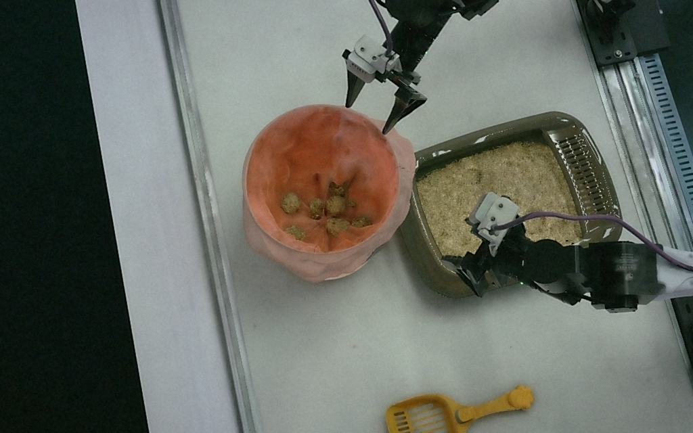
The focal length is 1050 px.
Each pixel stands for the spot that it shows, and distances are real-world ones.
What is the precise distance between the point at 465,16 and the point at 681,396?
75.2cm

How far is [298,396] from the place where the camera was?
1724 millimetres

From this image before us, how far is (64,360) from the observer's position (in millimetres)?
2500

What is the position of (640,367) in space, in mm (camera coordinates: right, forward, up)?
(488, 1740, -250)

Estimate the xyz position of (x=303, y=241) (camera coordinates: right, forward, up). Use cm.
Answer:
(-7.3, 177.9, -4.2)

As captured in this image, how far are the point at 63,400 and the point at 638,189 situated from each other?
1423 millimetres

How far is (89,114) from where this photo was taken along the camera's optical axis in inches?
105.41

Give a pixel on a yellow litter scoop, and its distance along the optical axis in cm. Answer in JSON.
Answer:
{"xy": [502, 403], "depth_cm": 170.3}

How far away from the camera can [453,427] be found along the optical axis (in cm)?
170.0

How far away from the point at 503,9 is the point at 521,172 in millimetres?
322

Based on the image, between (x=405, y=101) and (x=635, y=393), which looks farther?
(x=635, y=393)

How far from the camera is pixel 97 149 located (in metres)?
2.651

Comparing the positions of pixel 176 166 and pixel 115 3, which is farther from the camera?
pixel 176 166

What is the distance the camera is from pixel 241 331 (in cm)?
176.6

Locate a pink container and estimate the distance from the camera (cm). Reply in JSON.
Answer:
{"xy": [390, 152], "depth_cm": 158.5}

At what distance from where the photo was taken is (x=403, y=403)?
1.704 m

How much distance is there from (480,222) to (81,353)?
4.837ft

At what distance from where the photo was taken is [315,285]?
1.777m

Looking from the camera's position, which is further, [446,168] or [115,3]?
[446,168]
